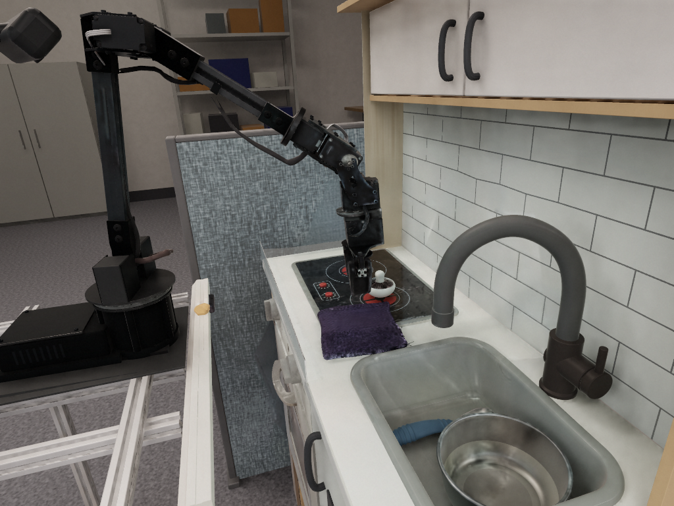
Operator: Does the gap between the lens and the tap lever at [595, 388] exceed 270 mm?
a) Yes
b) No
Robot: a)
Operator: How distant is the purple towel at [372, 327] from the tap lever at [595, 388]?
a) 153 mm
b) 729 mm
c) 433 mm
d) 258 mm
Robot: d)
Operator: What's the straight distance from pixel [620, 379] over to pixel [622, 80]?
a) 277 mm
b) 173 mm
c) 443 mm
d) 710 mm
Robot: a)
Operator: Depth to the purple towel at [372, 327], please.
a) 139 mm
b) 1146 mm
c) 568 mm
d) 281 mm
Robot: c)
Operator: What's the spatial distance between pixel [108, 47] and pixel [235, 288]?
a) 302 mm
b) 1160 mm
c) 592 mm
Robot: c)
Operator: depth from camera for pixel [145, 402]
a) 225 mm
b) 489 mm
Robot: b)
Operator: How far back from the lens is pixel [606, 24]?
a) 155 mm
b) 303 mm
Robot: b)
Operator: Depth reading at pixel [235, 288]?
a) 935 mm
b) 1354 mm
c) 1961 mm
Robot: a)
